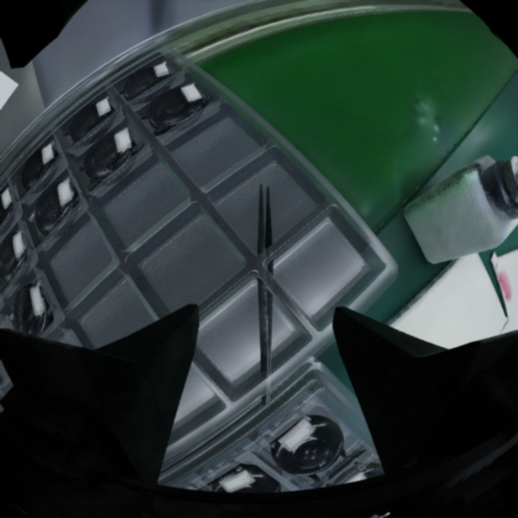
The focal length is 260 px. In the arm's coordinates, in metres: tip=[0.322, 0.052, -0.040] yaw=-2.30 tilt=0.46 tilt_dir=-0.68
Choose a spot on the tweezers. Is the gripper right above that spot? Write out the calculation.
Tweezers: at (265, 350)
Going straight down, the gripper lands at: (264, 314)
Error right in the image ≈ 0.001 m
Error up in the image ≈ -0.021 m
Image right, in the arm's axes = (cos(yaw), sin(yaw)) = (cos(-2.30), sin(-2.30)) = (-0.666, -0.746)
Image up, in the arm's axes = (-sin(yaw), cos(yaw)) = (0.746, -0.666)
Move = error right × image right + error up × image up = 0.001 × (-0.666, -0.746) + (-0.021) × (0.746, -0.666) = (-0.016, 0.013) m
Goal = tip + move = (0.322, 0.052) + (-0.016, 0.013) = (0.306, 0.065) m
Distance to move = √((-0.016)² + 0.013²) = 0.021 m
Lined up (within 0.02 m)? 0.021 ≥ 0.02, so no
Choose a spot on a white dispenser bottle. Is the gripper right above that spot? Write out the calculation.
White dispenser bottle: at (447, 218)
Going straight down, the gripper lands at: (264, 314)
Error right in the image ≈ 0.119 m
Error up in the image ≈ 0.059 m
Image right, in the arm's axes = (cos(yaw), sin(yaw)) = (cos(-2.30), sin(-2.30)) = (-0.666, -0.746)
Image up, in the arm's axes = (-sin(yaw), cos(yaw)) = (0.746, -0.666)
Move = error right × image right + error up × image up = 0.119 × (-0.666, -0.746) + 0.059 × (0.746, -0.666) = (-0.035, -0.128) m
Goal = tip + move = (0.322, 0.052) + (-0.035, -0.128) = (0.287, -0.076) m
Distance to move = √((-0.035)² + (-0.128)²) = 0.133 m
Lined up (within 0.02 m)? 0.133 ≥ 0.02, so no
